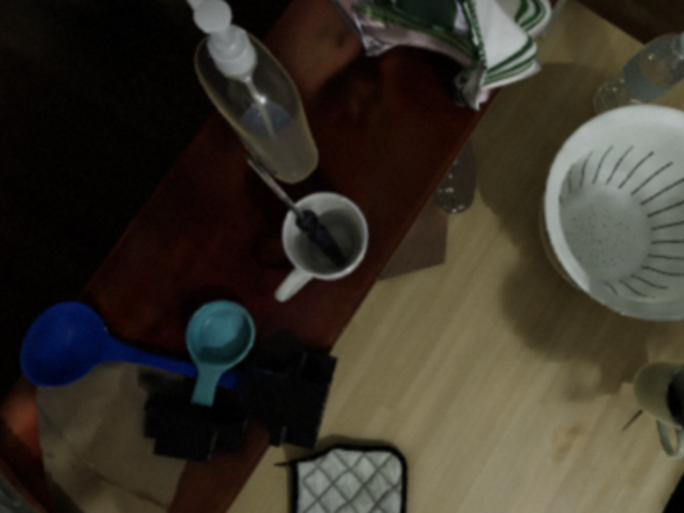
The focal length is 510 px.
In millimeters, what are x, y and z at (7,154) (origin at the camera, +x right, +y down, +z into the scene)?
(-1054, -324, 1763)

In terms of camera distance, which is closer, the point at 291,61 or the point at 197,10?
the point at 197,10

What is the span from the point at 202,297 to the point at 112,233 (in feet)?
4.153

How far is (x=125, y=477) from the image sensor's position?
57.9 cm

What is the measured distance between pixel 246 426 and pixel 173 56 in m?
1.526

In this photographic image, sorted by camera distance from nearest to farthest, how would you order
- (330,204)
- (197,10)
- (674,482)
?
(197,10), (330,204), (674,482)

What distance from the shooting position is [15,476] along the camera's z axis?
0.589 metres

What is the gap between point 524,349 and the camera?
2.381 ft

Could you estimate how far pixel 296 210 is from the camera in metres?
0.489

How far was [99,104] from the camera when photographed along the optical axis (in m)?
1.764

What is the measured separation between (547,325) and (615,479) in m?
0.241

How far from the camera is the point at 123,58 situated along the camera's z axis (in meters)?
1.775

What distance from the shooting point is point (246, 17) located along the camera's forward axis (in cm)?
176.8

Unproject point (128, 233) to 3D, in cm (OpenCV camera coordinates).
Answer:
(-23.6, -2.6, 60.7)

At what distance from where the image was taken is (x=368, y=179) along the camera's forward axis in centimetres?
59.9

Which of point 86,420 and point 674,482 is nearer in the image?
point 86,420

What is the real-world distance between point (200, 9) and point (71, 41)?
1735mm
